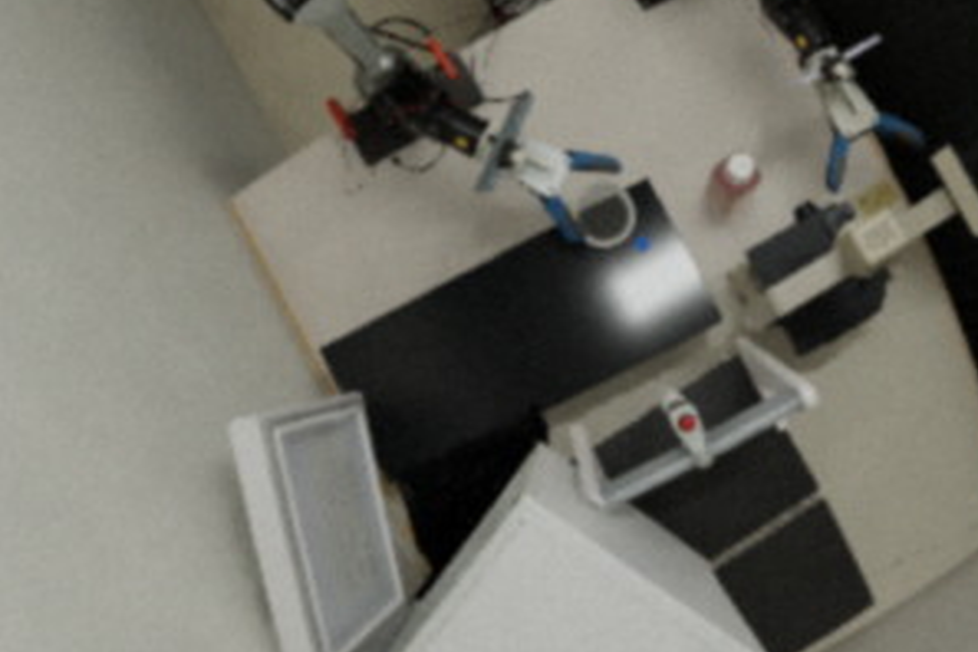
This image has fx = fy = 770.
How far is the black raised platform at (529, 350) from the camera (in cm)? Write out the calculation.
Physical size ≈ 23.6 cm
Opposite edges: (484, 262), (557, 404)
Size in the image = √((557 - 484)² + (404 - 262)²) = 160 px
Distance = focal length × physical size / size in the image = 770 × 23.6 / 160 = 113.6 cm
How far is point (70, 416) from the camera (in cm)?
68.8
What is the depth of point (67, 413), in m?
0.69
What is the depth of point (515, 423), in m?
1.11
